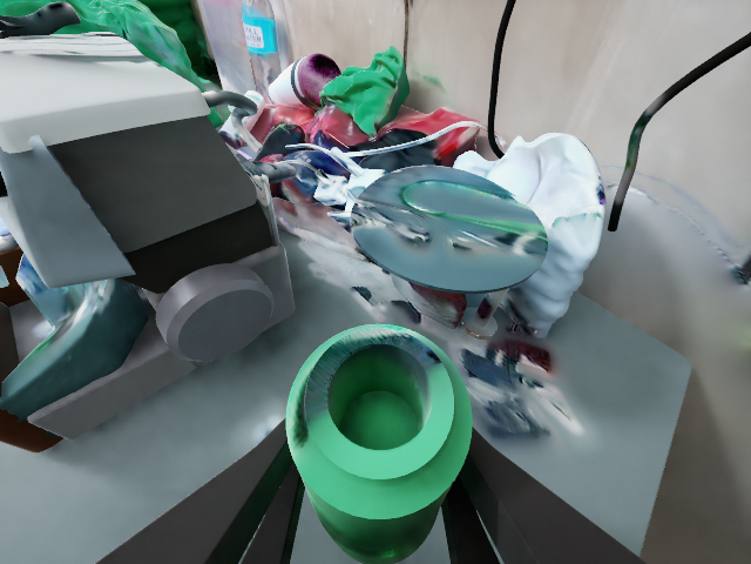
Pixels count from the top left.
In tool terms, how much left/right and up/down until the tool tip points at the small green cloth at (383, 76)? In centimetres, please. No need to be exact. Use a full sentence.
Aiming the tool tip at the small green cloth at (383, 76) without moving forward requires 1 centimetre to the right and 19 centimetres up.
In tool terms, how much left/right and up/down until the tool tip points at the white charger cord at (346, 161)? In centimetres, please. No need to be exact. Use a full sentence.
Aiming the tool tip at the white charger cord at (346, 161) without moving forward requires 3 centimetres to the left and 9 centimetres up.
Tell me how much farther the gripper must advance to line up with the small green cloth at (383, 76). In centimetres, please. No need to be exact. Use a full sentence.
The axial distance from the jaws to the small green cloth at (383, 76) is 34 centimetres.
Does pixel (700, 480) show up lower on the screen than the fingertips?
Yes.
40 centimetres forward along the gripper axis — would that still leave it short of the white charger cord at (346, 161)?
No.
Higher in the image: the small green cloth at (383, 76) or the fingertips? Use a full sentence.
The small green cloth at (383, 76) is higher in the image.
